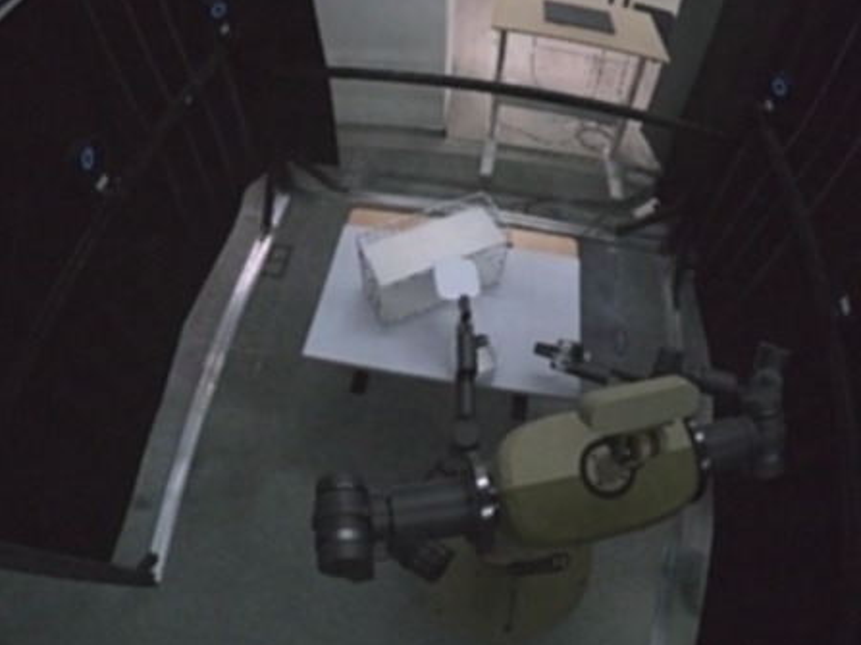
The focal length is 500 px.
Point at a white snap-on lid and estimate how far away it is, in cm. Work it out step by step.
Location: (457, 276)
Edge pixels: (433, 279), (477, 279)
Apparent size = 477 - 433 = 44 px
Real size ≈ 11.5 cm
Distance = focal length · real size / apparent size = 500 · 11.5 / 44 = 130.7 cm
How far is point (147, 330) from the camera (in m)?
1.799
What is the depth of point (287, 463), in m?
1.915
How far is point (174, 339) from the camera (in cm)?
200.0
